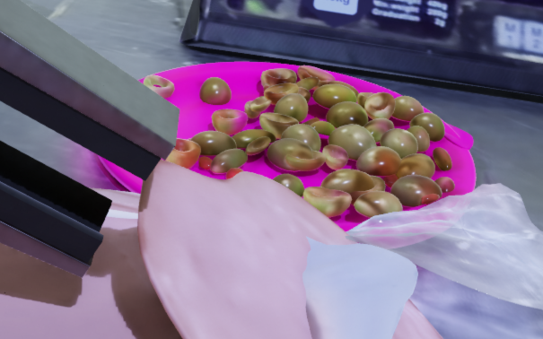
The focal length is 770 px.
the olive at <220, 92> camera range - 0.397 metres
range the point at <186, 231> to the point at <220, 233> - 0.014 metres
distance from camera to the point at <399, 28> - 0.467 metres
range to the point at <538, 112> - 0.473 metres
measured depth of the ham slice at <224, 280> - 0.196 metres
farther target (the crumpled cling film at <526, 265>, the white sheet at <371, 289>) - The crumpled cling film
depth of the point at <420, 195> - 0.322 metres
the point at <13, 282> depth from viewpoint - 0.210 metres
